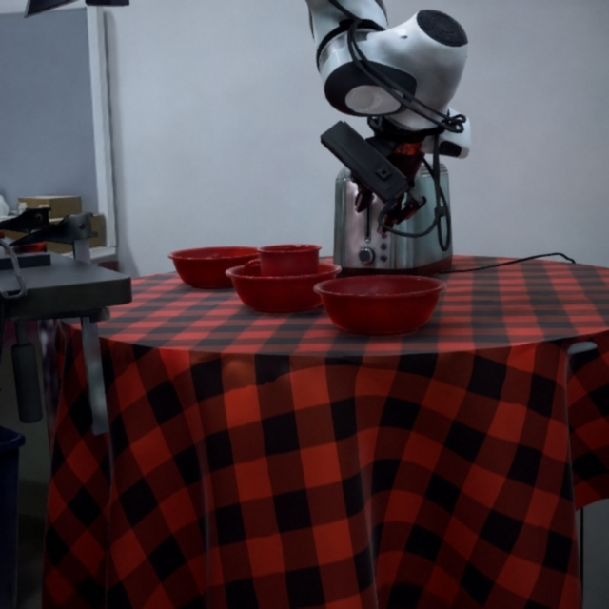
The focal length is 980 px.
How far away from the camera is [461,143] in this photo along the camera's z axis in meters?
1.29

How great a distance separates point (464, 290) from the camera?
58.37 inches

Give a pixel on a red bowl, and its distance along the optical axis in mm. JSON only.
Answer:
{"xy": [364, 317], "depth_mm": 1147}

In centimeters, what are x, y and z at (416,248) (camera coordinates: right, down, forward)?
(18.1, -9.0, 158.3)

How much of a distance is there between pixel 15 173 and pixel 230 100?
629 mm

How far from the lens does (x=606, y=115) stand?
181.5cm

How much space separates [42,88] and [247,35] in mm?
561

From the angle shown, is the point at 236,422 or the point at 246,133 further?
the point at 246,133

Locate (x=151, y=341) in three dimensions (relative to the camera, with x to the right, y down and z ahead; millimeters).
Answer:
(-185, 44, 1190)

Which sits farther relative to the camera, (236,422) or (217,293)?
(217,293)

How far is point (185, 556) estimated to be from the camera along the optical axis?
1.20m

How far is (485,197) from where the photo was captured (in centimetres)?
194.5

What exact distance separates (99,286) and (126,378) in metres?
0.28

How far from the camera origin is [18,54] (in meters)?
2.37

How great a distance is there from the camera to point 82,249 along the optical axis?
3.687 feet

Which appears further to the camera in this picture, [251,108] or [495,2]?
[251,108]

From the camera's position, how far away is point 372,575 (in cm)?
109.0

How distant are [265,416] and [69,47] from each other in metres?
1.51
